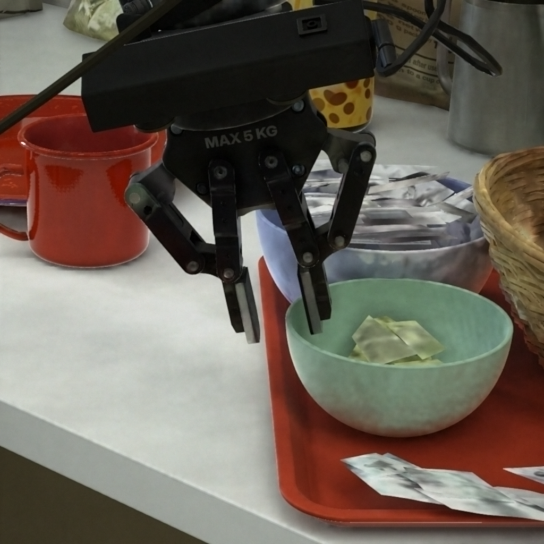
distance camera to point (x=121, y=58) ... 0.812 metres
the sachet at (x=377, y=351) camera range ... 0.948 metres
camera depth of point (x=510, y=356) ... 1.036 metres
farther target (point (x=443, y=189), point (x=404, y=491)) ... point (x=443, y=189)
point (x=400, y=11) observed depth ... 0.881 metres
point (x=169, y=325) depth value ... 1.074 metres
